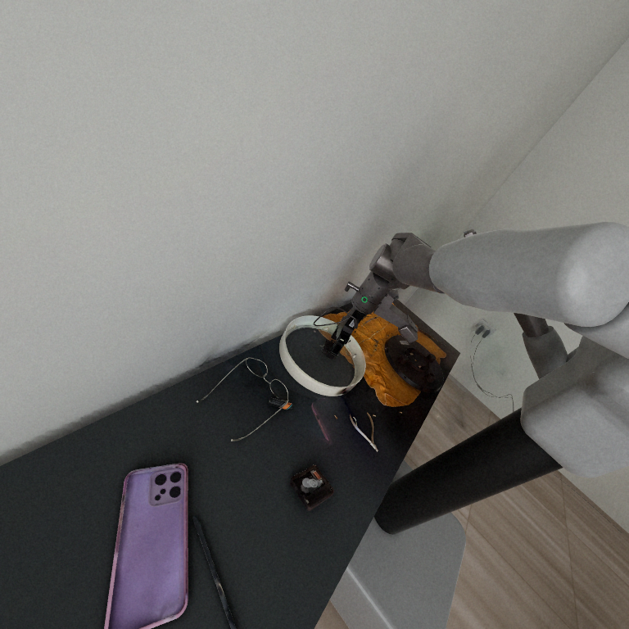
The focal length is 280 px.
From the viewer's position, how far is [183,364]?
0.518 metres

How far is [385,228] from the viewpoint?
79.7cm

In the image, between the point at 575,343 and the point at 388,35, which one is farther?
the point at 575,343

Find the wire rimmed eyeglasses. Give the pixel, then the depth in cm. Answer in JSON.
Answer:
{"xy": [263, 369], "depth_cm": 56.9}

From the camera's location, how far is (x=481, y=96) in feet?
2.151

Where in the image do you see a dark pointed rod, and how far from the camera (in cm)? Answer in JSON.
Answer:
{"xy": [206, 551], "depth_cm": 35.9}

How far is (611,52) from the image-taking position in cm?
132.8

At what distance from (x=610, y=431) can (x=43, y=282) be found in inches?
32.26

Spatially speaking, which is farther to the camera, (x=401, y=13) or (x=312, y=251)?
(x=312, y=251)

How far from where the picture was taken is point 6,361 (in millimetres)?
279

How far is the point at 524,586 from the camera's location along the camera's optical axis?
1.289m

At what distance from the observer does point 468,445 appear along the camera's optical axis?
71.4cm

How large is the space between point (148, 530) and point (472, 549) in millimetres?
1570

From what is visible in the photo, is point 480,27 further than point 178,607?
Yes

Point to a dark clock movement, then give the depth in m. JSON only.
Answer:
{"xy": [318, 492], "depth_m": 0.459}

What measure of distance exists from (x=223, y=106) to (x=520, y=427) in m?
0.776

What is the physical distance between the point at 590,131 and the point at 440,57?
5.825 feet

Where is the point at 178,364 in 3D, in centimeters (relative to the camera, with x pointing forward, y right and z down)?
(50.6, -24.3, 8.9)

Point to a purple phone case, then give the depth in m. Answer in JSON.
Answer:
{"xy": [146, 567], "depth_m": 0.329}

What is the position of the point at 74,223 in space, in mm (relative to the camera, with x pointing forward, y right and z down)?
(240, -205, -77)

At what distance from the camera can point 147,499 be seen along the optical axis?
0.372 meters
